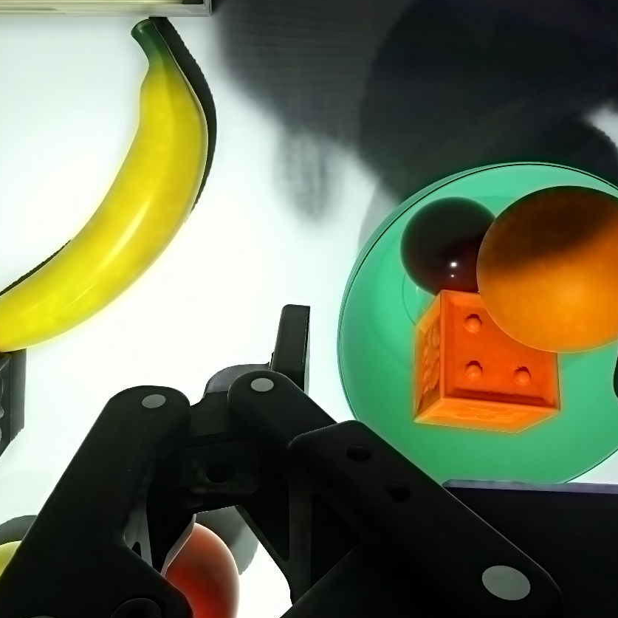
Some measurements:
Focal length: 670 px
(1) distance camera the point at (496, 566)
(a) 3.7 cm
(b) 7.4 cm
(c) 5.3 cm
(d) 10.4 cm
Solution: (b) 7.4 cm
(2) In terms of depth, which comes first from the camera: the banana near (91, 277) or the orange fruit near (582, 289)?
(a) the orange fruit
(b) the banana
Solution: (a) the orange fruit
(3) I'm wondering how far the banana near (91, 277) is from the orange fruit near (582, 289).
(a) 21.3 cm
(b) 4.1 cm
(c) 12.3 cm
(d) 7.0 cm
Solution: (a) 21.3 cm
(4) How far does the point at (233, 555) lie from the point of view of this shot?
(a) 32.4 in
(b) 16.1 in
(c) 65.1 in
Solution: (b) 16.1 in
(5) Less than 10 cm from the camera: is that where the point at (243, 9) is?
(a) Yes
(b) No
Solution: (b) No
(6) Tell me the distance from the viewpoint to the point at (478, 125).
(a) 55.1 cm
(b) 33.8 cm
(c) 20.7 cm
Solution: (b) 33.8 cm
